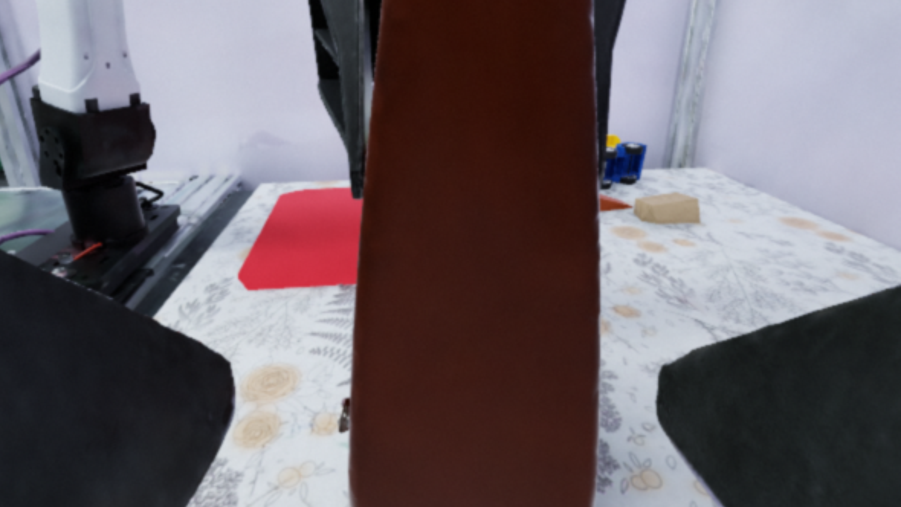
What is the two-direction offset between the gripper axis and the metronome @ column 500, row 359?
right by 1.7 cm and down by 2.0 cm

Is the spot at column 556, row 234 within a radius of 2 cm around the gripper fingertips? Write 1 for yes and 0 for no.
0

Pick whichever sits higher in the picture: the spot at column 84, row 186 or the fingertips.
the spot at column 84, row 186

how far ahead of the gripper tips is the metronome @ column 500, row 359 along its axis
2.8 cm

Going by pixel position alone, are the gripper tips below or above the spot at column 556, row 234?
below

